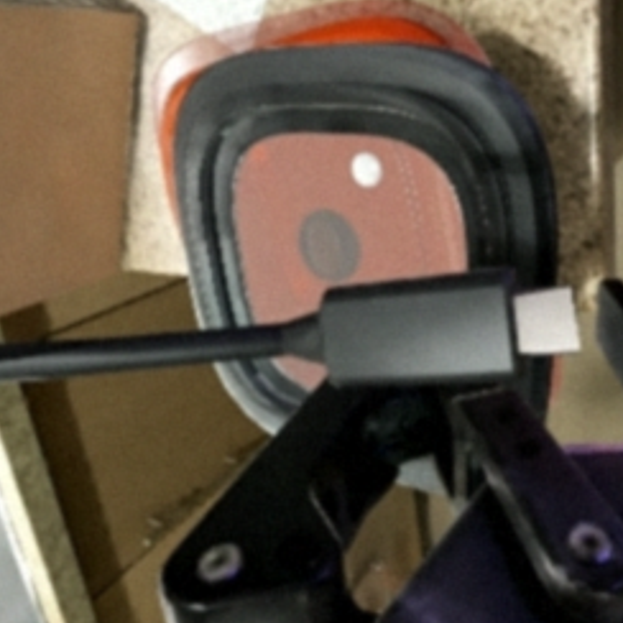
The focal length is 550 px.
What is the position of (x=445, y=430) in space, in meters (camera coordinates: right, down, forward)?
(0.031, 0.025, 0.121)

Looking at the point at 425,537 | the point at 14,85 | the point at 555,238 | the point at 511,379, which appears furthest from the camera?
the point at 425,537

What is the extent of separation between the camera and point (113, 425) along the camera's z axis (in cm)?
77.9

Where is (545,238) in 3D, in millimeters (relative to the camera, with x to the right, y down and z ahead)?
(73, -23, 157)

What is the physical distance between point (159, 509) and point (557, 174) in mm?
775

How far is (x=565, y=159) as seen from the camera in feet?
0.642

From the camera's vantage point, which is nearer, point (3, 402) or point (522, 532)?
point (522, 532)

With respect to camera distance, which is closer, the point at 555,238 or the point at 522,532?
the point at 522,532

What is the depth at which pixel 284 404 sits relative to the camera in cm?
26.7

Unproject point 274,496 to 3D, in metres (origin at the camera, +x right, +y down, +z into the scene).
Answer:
(-0.004, 0.027, 0.091)

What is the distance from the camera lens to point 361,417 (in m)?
0.109

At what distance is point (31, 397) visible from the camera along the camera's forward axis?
2.297 feet

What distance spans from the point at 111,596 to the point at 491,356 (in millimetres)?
860

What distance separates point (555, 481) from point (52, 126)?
1.031 ft

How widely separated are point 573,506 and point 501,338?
0.027m

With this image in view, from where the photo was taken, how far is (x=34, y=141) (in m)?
0.312

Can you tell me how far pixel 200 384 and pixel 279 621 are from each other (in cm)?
80.9

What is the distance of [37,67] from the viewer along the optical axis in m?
0.288

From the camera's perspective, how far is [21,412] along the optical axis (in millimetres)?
676

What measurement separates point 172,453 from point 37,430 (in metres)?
0.191

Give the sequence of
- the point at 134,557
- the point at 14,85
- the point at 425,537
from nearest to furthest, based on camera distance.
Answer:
1. the point at 14,85
2. the point at 134,557
3. the point at 425,537

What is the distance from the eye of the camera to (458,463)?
0.339ft

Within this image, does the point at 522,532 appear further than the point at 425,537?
No
